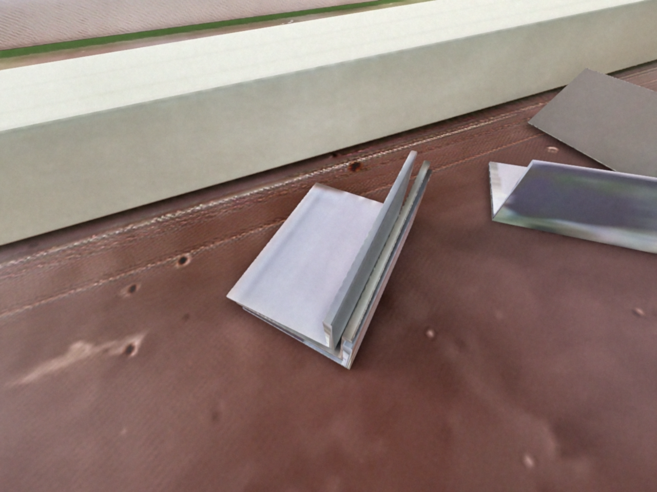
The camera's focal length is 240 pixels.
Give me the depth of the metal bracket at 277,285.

The image puts the metal bracket at 277,285 at a depth of 7.3 centimeters.

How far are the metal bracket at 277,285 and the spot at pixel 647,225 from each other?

From the metal bracket at 277,285 to the spot at pixel 647,225 it is 11.8 centimeters.

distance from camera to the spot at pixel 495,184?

The spot at pixel 495,184 sits 10.1 centimeters from the camera.

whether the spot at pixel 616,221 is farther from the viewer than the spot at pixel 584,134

nope

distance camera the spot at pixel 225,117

By my estimate, the spot at pixel 225,117 is 8.9 centimeters from the camera.

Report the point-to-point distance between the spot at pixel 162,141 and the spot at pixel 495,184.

Between the spot at pixel 162,141 and the spot at pixel 495,184, the distance is 13.4 centimeters.

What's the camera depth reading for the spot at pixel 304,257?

Relative to the camera, the spot at pixel 304,257 sits at a depth of 7.8 centimeters.

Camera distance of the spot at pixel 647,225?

The estimated depth of the spot at pixel 647,225 from the camera is 7.4 centimeters.

